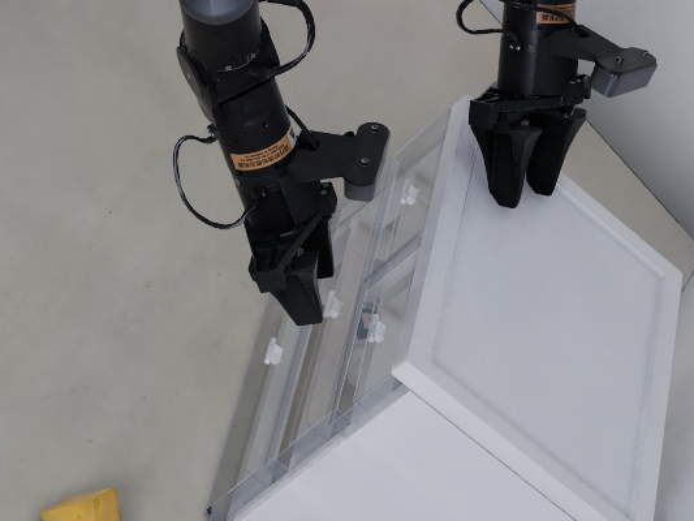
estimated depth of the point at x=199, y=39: 7.4 feet
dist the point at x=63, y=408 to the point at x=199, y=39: 1.0 feet
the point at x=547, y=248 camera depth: 8.1 feet
